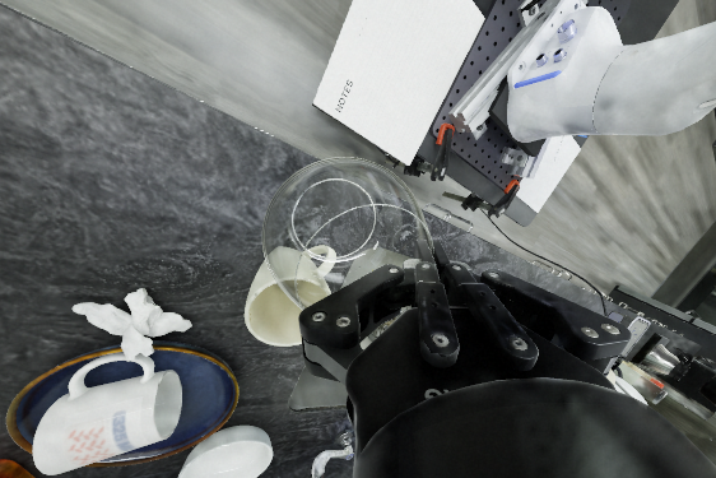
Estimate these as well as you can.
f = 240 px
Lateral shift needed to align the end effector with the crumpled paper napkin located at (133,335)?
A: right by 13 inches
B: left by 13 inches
B
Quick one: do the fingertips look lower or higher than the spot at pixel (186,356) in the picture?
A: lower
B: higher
B
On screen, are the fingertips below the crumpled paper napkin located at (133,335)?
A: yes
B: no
B
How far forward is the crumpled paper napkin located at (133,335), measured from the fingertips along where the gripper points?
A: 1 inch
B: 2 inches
B
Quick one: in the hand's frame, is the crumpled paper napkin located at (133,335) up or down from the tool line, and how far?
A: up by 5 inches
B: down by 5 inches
B
